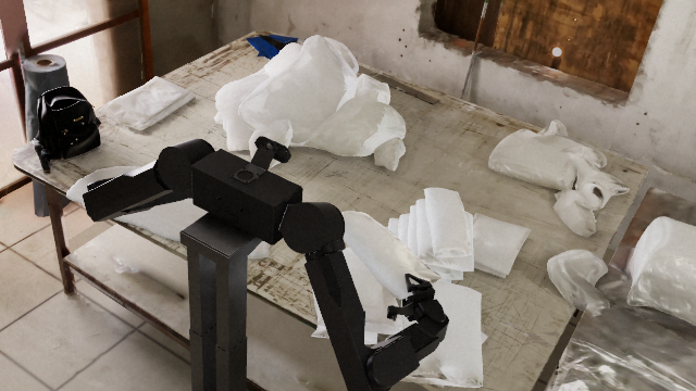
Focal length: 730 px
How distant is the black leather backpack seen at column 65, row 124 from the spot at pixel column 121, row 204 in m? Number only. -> 0.95
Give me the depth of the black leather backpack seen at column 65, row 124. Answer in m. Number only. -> 2.78
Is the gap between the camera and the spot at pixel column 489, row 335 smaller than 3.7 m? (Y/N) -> Y
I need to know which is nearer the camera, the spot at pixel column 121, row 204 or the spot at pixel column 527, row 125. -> spot at pixel column 121, row 204
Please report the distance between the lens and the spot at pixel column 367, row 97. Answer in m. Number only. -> 3.11
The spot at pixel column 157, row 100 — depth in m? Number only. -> 3.25
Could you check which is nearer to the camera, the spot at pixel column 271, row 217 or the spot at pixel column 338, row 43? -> spot at pixel column 271, row 217
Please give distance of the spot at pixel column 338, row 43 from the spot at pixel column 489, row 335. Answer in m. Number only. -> 1.69
